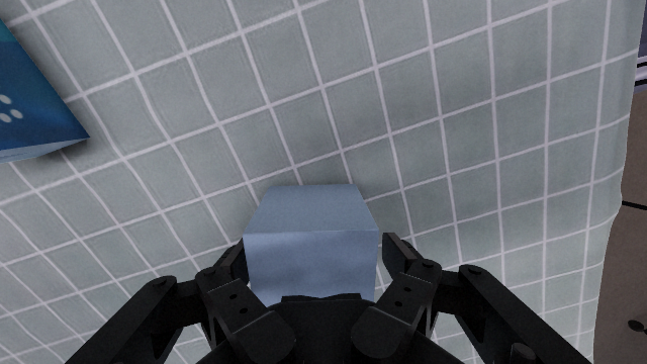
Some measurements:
1. what is distance of pixel column 201, row 84 to the camera
I need it in cm.
14.7 centimetres
2. Can you estimate how far pixel column 230, row 209 is from pixel column 480, row 199 in cm?
21.3 centimetres
3. Please estimate how far pixel column 64, row 37 lies from pixel column 160, row 92. I need it in cm.
6.3 centimetres
4. what is distance of pixel column 64, row 37 to the camera
I need it in cm.
13.8 centimetres
5. From the camera's point of view, which is nearer: pixel column 127, row 38 or pixel column 133, row 246?
Pixel column 127, row 38
6. For pixel column 480, row 199 and pixel column 160, row 92, whose distance to the camera is larger?
Pixel column 480, row 199
7. Along the viewing direction, how far away is pixel column 230, row 209 in cm?
18.1 centimetres
